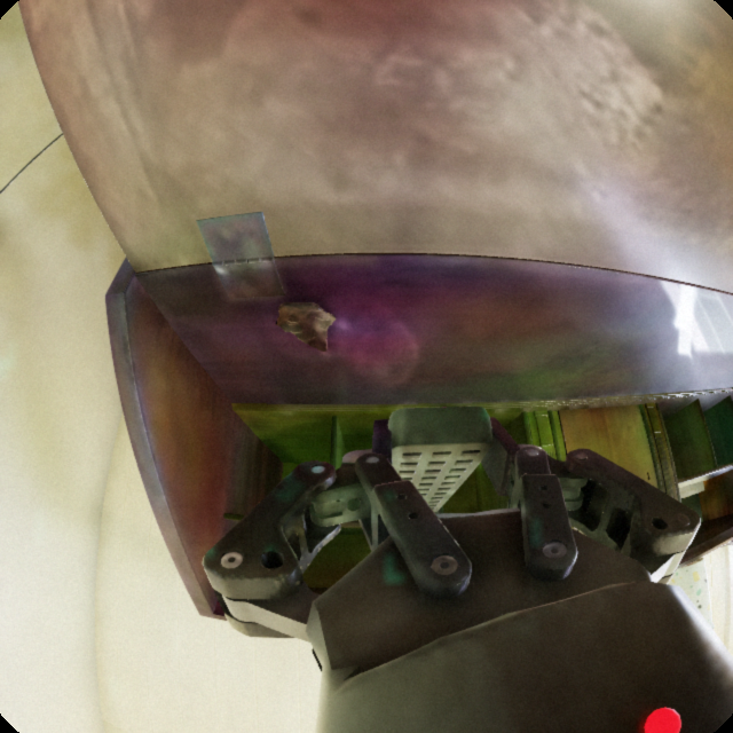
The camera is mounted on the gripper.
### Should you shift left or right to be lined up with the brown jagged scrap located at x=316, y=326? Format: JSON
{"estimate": "left"}

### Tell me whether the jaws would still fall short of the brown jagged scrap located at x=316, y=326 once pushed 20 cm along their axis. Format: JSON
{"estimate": false}

